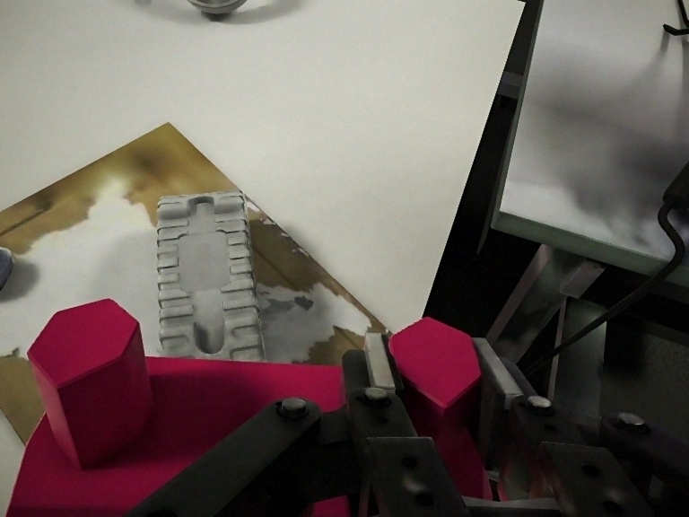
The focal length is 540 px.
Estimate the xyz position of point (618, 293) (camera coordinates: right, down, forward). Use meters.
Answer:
(0.531, 0.069, 1.036)

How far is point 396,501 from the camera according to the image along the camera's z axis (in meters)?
0.08

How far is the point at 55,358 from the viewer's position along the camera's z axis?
0.14 m

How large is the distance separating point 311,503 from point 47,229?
0.35m

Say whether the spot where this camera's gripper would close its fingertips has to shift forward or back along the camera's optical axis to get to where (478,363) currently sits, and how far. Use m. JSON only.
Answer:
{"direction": "back", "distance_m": 0.020}

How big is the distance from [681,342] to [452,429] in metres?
1.30

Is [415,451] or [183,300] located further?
[183,300]

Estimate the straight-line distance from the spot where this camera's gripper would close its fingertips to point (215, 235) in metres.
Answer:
0.20

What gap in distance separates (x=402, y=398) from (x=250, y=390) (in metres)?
0.07

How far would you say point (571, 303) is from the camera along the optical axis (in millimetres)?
1084

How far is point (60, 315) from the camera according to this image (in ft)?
0.50

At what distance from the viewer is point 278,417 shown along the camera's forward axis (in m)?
0.11

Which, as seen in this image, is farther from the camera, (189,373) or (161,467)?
(189,373)

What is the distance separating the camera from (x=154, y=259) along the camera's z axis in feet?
1.24

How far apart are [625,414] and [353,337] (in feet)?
0.80

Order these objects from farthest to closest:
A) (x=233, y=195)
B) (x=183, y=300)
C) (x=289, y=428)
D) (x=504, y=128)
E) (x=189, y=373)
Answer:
(x=504, y=128)
(x=233, y=195)
(x=183, y=300)
(x=189, y=373)
(x=289, y=428)

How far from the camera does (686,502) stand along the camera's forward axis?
10.7 centimetres

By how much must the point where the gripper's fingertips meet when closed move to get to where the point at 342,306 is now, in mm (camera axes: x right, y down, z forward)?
(-26, 0, 200)

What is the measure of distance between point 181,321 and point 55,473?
0.15 m

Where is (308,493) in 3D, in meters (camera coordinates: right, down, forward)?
(-0.008, 0.050, 0.114)

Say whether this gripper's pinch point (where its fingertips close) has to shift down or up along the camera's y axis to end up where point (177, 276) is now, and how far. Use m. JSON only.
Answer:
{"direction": "up", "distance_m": 0.022}

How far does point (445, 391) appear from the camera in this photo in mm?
140

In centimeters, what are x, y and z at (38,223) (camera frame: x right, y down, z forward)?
(-22.2, -2.5, 38.8)

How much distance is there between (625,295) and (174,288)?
0.97 m

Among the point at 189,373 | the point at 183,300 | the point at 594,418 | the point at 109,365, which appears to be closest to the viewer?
the point at 109,365

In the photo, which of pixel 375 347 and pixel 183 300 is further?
pixel 183 300

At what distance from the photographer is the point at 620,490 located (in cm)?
8.9
